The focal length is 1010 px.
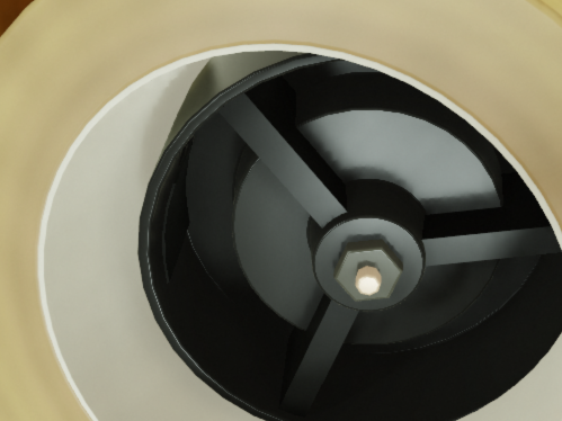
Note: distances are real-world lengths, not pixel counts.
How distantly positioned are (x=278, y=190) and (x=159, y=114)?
0.024 m

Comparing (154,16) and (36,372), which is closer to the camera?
(154,16)

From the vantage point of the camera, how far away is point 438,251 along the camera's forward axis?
6.30 inches

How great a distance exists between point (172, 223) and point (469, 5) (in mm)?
72

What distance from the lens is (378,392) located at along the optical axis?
18.6 centimetres

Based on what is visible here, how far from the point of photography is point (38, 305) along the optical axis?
15.2 cm

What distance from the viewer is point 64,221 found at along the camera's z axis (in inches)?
5.96

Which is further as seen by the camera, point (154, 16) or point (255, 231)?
point (255, 231)

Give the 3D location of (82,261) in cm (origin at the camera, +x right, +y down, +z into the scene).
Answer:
(-3.0, 0.8, 16.0)

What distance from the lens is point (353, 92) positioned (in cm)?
16.2

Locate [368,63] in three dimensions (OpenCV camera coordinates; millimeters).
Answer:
(11, -18, 122)

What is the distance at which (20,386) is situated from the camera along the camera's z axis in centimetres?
15.9

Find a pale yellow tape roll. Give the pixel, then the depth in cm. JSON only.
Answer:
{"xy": [549, 33], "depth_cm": 11.3}

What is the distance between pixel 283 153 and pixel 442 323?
46 mm

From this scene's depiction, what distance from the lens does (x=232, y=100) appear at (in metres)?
0.151

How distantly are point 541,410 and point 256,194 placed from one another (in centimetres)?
5.7

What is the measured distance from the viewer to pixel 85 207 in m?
0.157

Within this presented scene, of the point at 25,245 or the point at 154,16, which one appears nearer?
the point at 154,16
